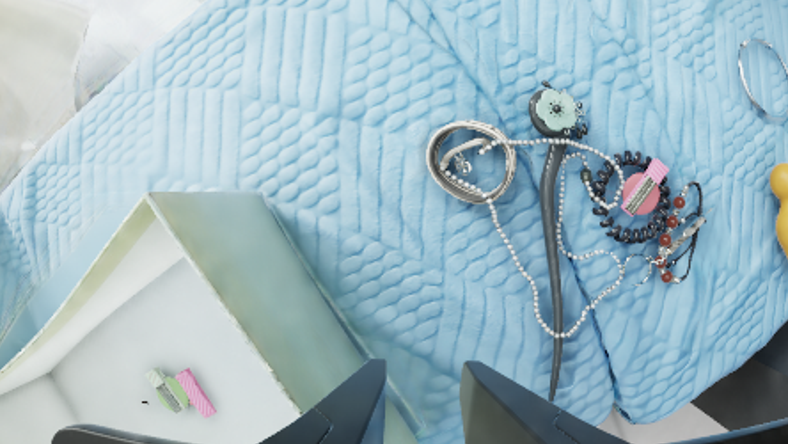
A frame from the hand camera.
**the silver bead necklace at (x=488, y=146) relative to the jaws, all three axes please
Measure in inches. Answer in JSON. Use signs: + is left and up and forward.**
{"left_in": -1.6, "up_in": 2.4, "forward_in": 4.7}

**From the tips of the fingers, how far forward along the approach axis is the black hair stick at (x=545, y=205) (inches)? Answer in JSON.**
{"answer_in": 4.9}

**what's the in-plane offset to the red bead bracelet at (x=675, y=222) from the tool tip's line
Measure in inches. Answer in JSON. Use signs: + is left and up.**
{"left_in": -6.4, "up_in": 1.1}

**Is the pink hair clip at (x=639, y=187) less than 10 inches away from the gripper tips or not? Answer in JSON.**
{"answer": true}

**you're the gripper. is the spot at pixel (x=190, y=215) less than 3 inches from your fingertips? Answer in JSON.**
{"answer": false}

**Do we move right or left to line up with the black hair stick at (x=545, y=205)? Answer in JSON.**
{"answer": "right"}

